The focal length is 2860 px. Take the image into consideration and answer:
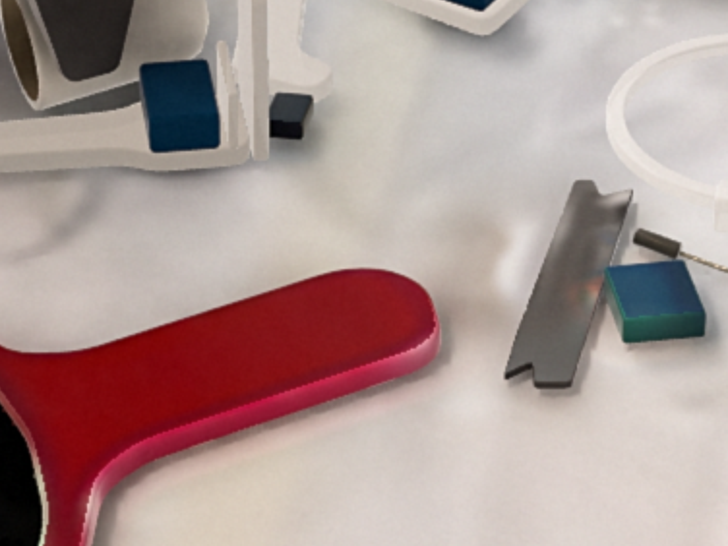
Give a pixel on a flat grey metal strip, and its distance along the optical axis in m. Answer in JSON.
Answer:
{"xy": [572, 318], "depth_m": 0.514}

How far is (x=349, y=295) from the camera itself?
20.37 inches

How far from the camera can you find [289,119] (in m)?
0.561

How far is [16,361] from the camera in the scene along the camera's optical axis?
50.7 centimetres

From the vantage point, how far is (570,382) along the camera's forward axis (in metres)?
0.501

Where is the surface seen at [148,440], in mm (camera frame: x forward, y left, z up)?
(489, 36, -28)

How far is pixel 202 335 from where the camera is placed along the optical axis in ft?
1.673

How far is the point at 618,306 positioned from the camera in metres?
0.511

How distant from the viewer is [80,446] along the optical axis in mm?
488

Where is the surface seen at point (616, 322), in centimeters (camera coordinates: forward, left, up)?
(51.4, -4.5, -0.9)

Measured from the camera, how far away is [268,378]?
1.641ft
